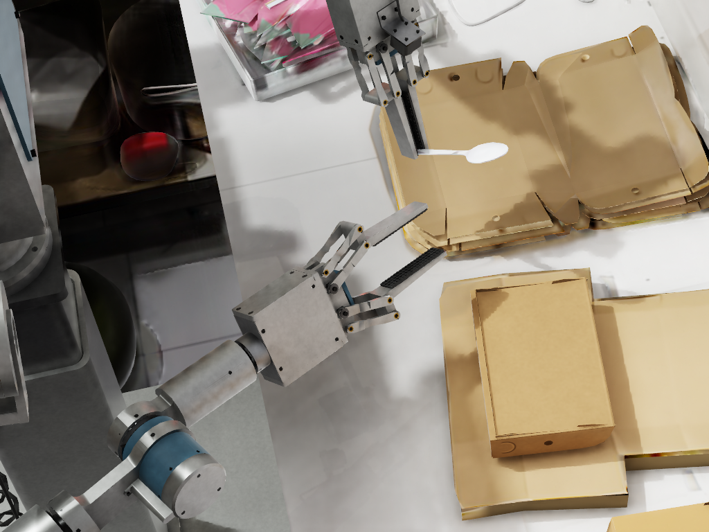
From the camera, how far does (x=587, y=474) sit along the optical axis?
1.53 m

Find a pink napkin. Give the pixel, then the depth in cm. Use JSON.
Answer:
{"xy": [289, 9], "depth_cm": 197.2}

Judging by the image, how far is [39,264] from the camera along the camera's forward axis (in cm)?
156.5

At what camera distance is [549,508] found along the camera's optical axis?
1541 mm

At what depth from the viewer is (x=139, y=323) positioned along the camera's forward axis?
2807mm

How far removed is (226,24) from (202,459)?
0.82 metres

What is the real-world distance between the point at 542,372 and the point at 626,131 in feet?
1.25

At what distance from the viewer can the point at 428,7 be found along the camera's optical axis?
6.394 ft

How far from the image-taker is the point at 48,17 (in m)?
2.60

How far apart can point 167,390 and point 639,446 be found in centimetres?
48.1

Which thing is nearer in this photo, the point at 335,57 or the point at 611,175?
the point at 611,175

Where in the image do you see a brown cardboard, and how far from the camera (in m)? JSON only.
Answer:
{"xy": [548, 73], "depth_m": 1.874}

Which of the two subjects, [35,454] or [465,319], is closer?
[465,319]

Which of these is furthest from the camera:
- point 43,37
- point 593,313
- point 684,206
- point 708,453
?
point 43,37

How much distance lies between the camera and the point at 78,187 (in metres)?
2.68

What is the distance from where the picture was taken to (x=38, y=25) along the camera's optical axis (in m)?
2.59

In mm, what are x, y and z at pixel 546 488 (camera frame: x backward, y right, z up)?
(-1527, 190, -219)

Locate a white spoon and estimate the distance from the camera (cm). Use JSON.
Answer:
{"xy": [485, 156], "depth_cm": 152.8}

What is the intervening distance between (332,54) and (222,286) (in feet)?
3.30

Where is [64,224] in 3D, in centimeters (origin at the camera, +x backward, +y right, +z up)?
(-296.5, -55.6, 8.0)
